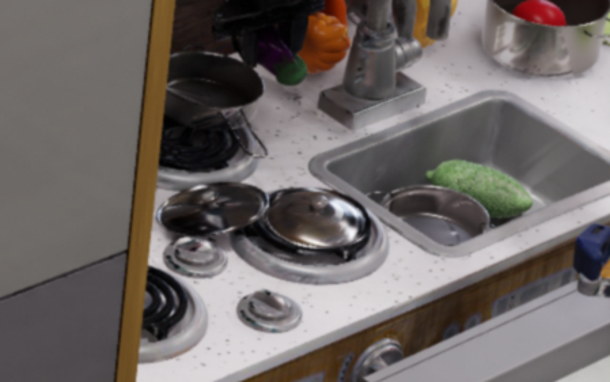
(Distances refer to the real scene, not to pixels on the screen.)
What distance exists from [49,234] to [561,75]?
78.7 cm

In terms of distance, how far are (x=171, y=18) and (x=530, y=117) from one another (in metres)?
0.690

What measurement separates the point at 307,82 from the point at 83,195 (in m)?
0.634

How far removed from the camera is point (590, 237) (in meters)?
2.945

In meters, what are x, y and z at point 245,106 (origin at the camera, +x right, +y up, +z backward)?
(-0.050, 0.071, -3.095)

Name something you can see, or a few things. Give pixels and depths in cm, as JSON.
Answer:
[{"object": "silver faucet", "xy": [374, 79], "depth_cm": 316.8}, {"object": "purple eggplant", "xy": [295, 71], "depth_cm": 303.4}, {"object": "silver pot lid", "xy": [315, 227], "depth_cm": 297.1}, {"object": "tall silver pot", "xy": [553, 45], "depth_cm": 325.2}, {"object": "green bitter melon", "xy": [492, 188], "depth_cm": 316.5}]

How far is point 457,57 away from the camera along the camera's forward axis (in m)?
3.293

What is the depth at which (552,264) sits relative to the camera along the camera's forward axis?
3.074m

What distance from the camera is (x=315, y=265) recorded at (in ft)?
9.732

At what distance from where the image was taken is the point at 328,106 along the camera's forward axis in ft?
10.423

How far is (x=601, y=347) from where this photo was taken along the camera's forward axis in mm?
2924

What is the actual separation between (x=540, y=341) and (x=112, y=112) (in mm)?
465

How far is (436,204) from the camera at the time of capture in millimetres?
3177

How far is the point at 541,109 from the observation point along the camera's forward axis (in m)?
3.230

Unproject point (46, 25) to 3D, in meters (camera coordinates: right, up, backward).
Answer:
(-0.176, 0.113, -2.511)
